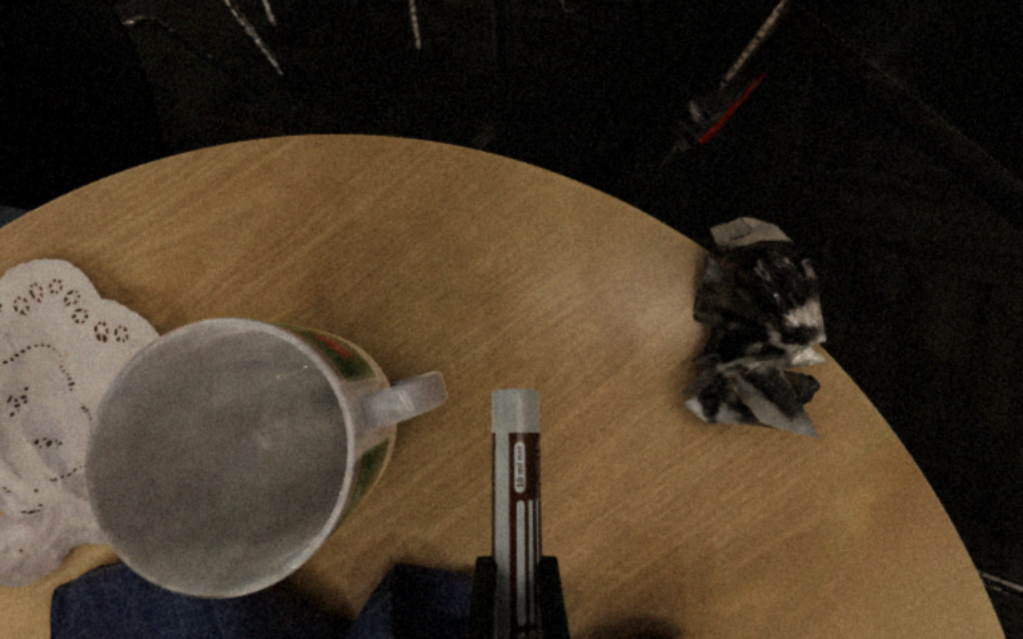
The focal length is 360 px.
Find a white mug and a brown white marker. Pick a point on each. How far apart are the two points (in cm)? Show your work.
White mug: at (275, 409), depth ≈ 23.7 cm
Brown white marker: at (521, 602), depth ≈ 11.0 cm
Offset across the image ≈ 16.3 cm
Depth offset = 23.7 − 11.0 = 12.7 cm
Total distance = √(offset across the image² + depth offset²) = √(16.3² + 12.7²) = 20.7 cm
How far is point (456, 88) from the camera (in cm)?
102.6
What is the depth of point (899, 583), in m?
0.223
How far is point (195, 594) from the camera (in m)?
0.150
